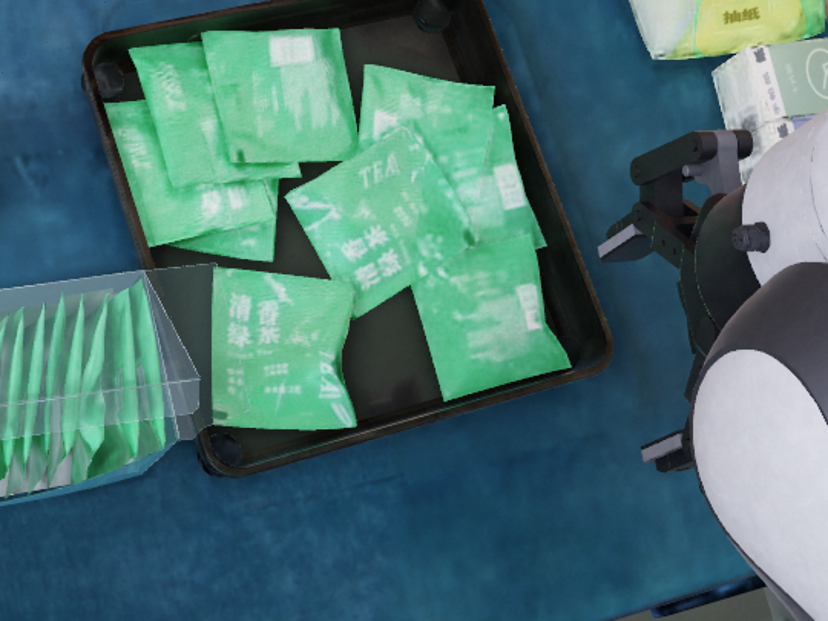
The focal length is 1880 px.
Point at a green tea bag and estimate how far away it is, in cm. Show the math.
Position in the image: (500, 315)
Edges: (469, 249), (507, 383)
Apparent span = sqrt((507 - 469)^2 + (383 - 249)^2) = 139 px
Real span ≈ 8.6 cm
Distance = focal length * real span / apparent span = 1880 * 8.6 / 139 = 116.3 cm
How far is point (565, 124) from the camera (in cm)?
123.2
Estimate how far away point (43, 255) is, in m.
1.09
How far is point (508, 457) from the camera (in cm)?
114.8
